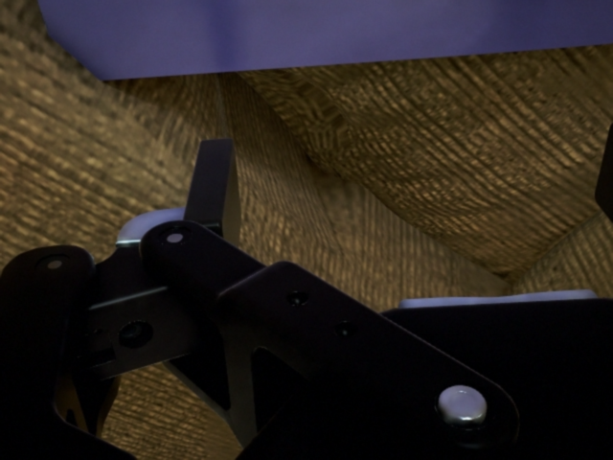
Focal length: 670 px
Point 94,37 or point 35,306, which one's closer?
A) point 35,306
B) point 94,37
=> A)
Point 591,329 or point 130,24, which one's closer?
A) point 591,329
B) point 130,24
=> A)
Point 24,110 or point 456,387, which one's closer?
A) point 24,110
B) point 456,387
=> B)
Please determine how far apart point 591,329 and point 24,110 are.
A) 62 millimeters
B) 127 millimeters
=> B)
Where along the depth axis is point 170,58, counting from the camera?
A) 266 millimeters
B) 706 millimeters
C) 433 millimeters
D) 163 millimeters
=> D)
